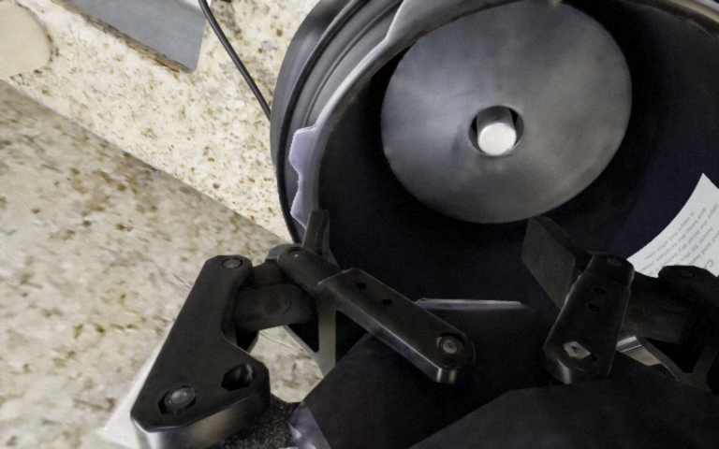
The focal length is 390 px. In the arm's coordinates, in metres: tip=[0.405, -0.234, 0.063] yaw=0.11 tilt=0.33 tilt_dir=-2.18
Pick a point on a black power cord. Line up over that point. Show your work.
Black power cord: pixel (217, 29)
Going straight down, the gripper lands at: (436, 118)
Error right in the image ≈ -0.194 m
Error up in the image ≈ 0.028 m
Image right, in the arm's axes = (cos(yaw), sin(yaw)) = (cos(0.11), sin(0.11)) = (0.994, 0.110)
Image up, in the arm's axes = (-sin(yaw), cos(yaw)) = (-0.110, 0.994)
Move = error right * image right + error up * image up = -0.194 * (0.994, 0.110) + 0.028 * (-0.110, 0.994) = (-0.196, 0.006) m
New position = tip + move = (0.405, -0.234) + (-0.196, 0.006) = (0.209, -0.228) m
Distance to move = sqrt((-0.196)^2 + 0.006^2) = 0.196 m
Already lined up (within 0.02 m)? 0.196 >= 0.02, so no
